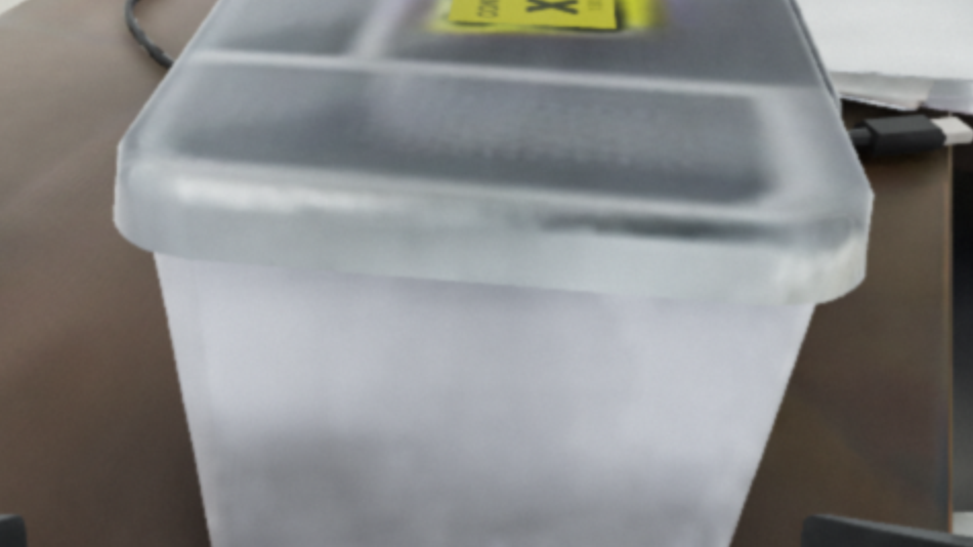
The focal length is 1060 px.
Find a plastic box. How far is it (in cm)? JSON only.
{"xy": [410, 257], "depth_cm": 12.3}
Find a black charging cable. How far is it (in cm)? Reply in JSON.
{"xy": [894, 136], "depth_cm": 28.7}
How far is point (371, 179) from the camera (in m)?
0.124
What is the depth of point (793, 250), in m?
0.115
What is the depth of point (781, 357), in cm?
13.0
